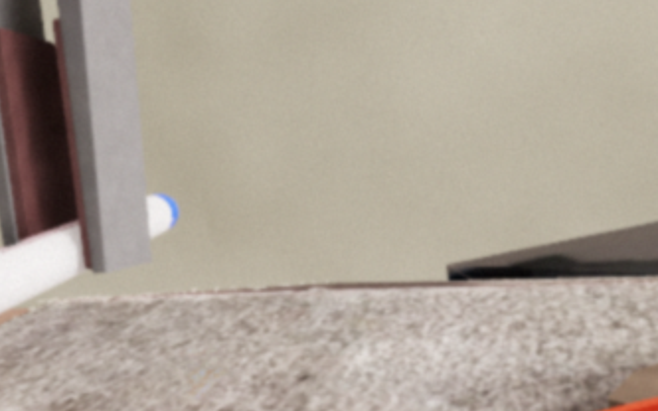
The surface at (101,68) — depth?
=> 15.3cm.
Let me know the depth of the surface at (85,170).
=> 14.9cm.
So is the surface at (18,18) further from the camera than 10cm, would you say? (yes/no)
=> Yes.
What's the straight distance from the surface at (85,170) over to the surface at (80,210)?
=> 0.9cm.
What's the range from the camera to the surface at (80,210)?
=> 15.1cm.
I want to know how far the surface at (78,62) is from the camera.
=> 14.9cm.
